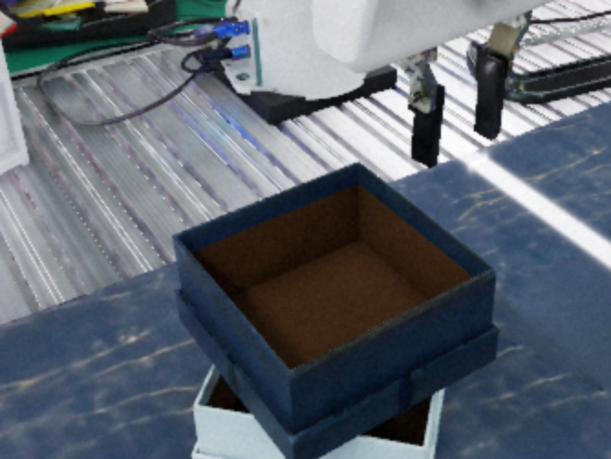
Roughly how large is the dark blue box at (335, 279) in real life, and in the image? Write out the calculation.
Physical span ≈ 15.6 cm
Opposite edges: (219, 342), (439, 225)
Span in the image = sqrt((439 - 219)^2 + (342 - 225)^2) = 249 px
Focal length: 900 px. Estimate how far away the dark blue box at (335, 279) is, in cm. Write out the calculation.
Depth = focal length * physical span / span in the image = 900 * 15.6 / 249 = 56.4 cm
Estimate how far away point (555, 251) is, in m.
0.799
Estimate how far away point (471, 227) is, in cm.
83.0
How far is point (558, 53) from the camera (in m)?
1.133
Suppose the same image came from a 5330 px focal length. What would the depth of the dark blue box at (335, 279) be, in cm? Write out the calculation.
Depth = focal length * physical span / span in the image = 5330 * 15.6 / 249 = 333.9 cm
